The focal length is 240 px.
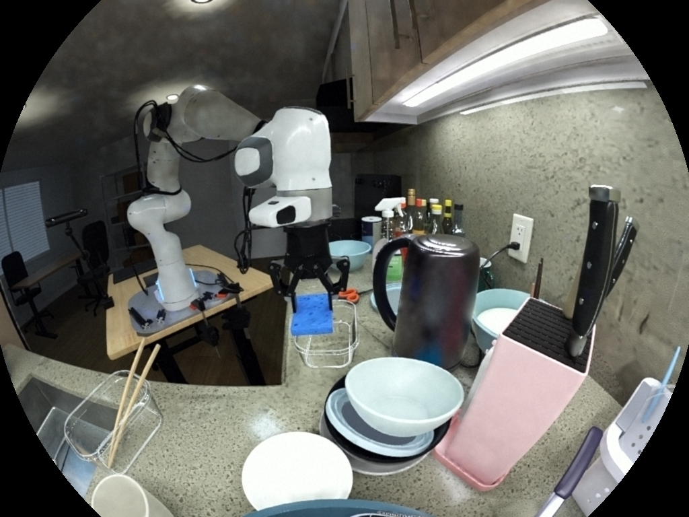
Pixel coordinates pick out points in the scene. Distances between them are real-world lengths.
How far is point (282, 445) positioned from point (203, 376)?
5.104ft

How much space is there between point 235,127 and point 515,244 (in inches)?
28.58

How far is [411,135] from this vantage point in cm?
108.7

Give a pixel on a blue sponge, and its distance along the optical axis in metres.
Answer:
[311,313], 0.431 metres

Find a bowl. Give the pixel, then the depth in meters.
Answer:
[400,402], 0.297 meters

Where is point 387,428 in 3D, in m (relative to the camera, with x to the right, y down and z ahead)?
(0.045, 0.176, 0.208)

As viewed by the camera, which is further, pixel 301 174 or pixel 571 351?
pixel 301 174

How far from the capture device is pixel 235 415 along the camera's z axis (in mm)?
328

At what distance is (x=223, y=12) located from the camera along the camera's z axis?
82.4 cm

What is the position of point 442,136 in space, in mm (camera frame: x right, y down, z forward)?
(384, -476, 825)

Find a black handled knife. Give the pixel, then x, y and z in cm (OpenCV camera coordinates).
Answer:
[603,208], at (16.3, -3.2, 8.9)

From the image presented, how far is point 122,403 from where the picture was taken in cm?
23.5

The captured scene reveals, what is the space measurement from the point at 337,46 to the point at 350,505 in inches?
81.85

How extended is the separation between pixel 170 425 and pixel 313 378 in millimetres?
290

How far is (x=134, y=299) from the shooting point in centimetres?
79.5

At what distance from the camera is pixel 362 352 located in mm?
489

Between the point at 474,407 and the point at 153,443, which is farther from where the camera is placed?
the point at 153,443

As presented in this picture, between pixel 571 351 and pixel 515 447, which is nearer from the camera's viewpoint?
pixel 571 351

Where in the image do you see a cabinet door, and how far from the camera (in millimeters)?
(363, 56), 690 millimeters

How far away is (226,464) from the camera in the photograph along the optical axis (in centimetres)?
23.5

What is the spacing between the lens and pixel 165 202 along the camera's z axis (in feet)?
2.136
